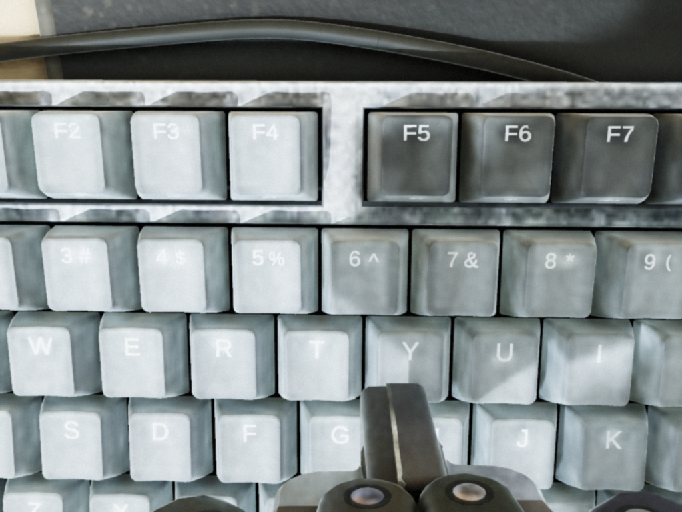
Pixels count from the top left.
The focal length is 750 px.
[request] How big is the depth gap between the black keyboard cable near (404, 43) and the point at (623, 191), in metres?
[reply] 0.026 meters more distance.
[request] Please give distance of the black keyboard cable near (404, 43) from the point at (637, 327). [metres]
[reply] Around 0.080 meters.
[request] How far does the camera sit from the point at (344, 377), in metres?
[reply] It's 0.154 meters away.
[request] How far is the point at (477, 200) from me, looking through this camera, in metres?
[reply] Somewhere near 0.151 meters.
[request] distance from camera to the point at (253, 316), in metres?
[reply] That's 0.161 meters.
[request] Estimate the distance that separates the point at (248, 483) and the point at (477, 200). [metres]
[reply] 0.080 meters or so.
[request] Less than 0.09 meters from the camera: is that where the point at (248, 483) is? (yes/no)
[reply] No
